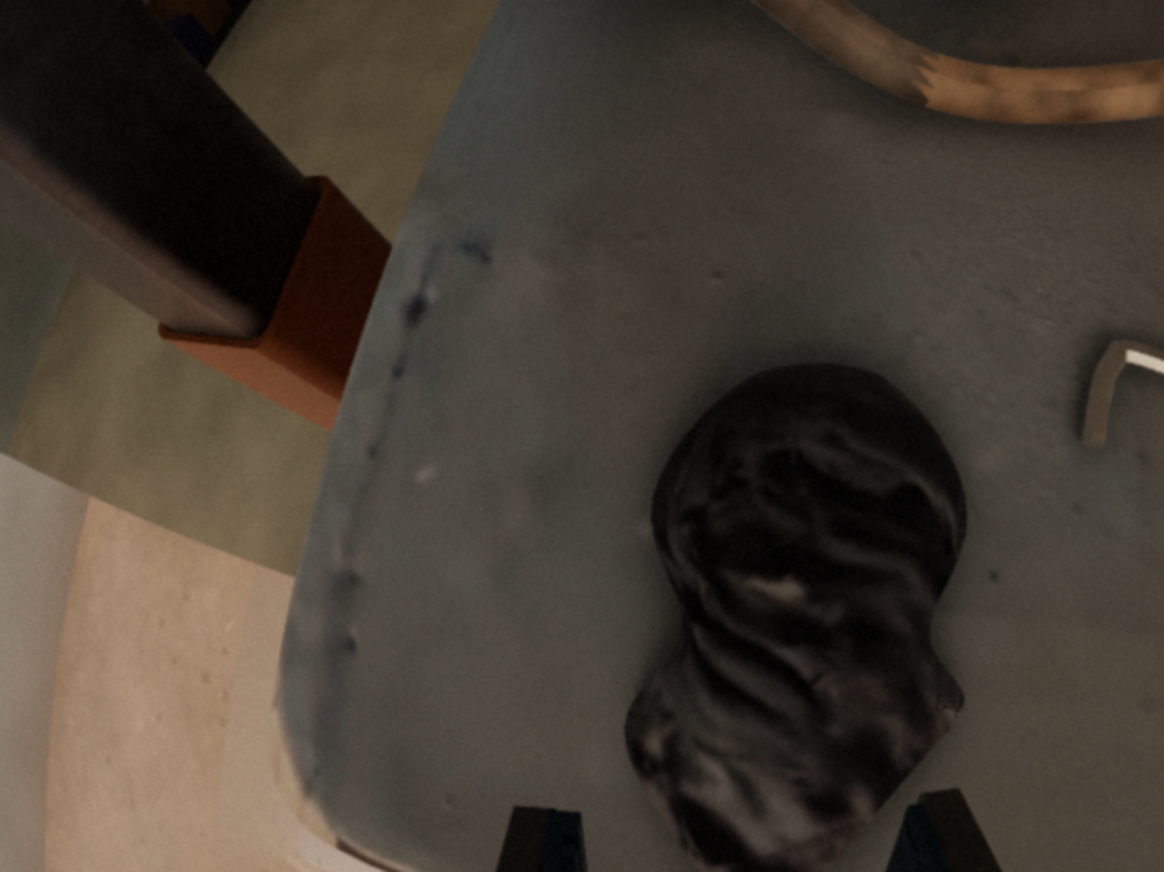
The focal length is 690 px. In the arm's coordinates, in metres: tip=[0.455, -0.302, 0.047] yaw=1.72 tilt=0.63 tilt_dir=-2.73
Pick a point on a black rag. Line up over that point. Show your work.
Black rag: pixel (782, 726)
Where the gripper would land: (763, 777)
Gap right in the picture ≈ 0.005 m
Gap up in the picture ≈ 0.012 m
Picture right, in the arm's axes = (cos(yaw), sin(yaw)) = (cos(1.72), sin(1.72)) = (-0.149, 0.989)
Picture up, in the arm's axes = (-sin(yaw), cos(yaw)) = (-0.989, -0.149)
Move = gap right × picture right + gap up × picture up = 0.005 × (-0.149, 0.989) + 0.012 × (-0.989, -0.149) = (-0.013, 0.003) m
New position = tip + move = (0.455, -0.302) + (-0.013, 0.003) = (0.442, -0.299) m
Length of the move = √((-0.013)² + 0.003²) = 0.013 m
Lined up to begin with (within 0.02 m)? 0.013 < 0.02, so yes
